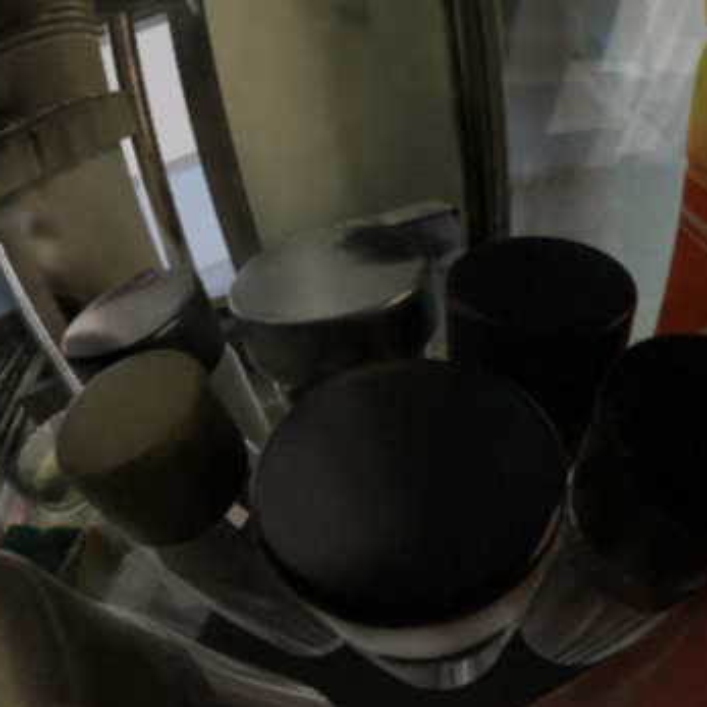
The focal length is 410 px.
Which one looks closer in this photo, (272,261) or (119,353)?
(119,353)

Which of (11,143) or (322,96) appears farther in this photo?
(322,96)

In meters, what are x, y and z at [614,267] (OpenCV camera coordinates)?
(0.051, -0.016, 0.068)

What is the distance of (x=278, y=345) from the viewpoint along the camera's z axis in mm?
83

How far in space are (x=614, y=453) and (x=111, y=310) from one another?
112mm

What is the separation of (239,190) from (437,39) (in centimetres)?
29.4

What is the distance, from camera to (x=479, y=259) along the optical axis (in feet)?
0.262

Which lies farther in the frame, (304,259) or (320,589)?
(304,259)

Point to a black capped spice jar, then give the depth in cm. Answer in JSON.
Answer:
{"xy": [390, 540], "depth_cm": 3.9}

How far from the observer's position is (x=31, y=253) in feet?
0.583

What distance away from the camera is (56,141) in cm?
15.2

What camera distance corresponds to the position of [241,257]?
0.523 m

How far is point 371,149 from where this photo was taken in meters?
0.348

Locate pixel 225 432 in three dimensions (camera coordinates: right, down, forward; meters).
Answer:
(-0.020, 0.012, 0.061)

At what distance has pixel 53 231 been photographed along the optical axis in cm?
17.8

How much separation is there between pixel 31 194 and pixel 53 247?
0.033 metres

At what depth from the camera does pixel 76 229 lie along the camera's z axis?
18.7cm

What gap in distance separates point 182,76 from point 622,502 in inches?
20.69
